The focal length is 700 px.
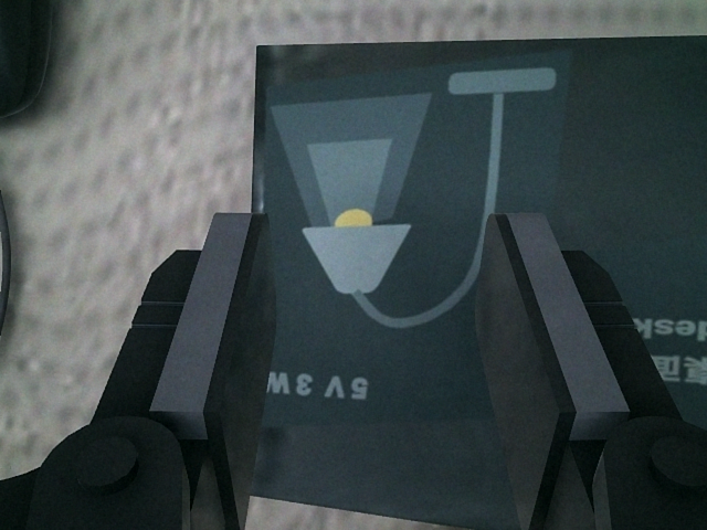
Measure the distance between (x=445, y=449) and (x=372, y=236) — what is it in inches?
1.83

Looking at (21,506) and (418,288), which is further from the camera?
(418,288)

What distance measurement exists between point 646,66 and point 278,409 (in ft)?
0.339

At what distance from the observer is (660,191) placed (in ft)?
0.453

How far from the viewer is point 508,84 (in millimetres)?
145

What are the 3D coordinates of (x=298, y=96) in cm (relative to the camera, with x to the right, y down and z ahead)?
(-1.2, -3.7, 15.4)

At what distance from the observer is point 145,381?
0.242 ft

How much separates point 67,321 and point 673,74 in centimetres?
19.7

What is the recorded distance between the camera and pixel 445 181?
0.146m

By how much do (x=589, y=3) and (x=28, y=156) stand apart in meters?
0.192

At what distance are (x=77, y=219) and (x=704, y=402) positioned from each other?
0.649 feet

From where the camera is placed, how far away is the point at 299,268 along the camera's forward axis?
0.152m

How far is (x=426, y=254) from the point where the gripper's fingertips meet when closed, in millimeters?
52

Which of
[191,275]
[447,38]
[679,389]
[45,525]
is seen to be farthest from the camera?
[447,38]

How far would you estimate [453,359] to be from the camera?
0.144 metres

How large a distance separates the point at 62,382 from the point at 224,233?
0.176 metres

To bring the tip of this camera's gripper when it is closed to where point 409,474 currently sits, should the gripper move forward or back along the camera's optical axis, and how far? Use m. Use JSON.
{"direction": "forward", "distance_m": 0.048}

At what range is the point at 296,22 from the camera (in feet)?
0.750

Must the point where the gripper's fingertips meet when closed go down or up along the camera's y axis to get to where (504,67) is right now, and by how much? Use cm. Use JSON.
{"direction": "up", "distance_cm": 4.5}

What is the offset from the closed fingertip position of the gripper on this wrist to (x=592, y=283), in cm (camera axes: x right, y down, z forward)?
(2.6, -0.2, -0.9)

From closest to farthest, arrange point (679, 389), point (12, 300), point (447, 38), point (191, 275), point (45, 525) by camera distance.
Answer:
point (45, 525) < point (191, 275) < point (679, 389) < point (447, 38) < point (12, 300)

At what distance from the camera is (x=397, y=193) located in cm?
14.8

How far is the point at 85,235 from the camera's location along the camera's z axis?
239mm

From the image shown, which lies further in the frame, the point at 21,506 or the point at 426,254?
the point at 426,254

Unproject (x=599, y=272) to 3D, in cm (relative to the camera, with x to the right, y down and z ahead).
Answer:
(3.1, 0.1, 8.9)

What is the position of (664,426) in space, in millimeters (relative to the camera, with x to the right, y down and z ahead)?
(28, 14, 63)

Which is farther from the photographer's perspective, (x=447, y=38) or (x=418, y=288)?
(x=447, y=38)
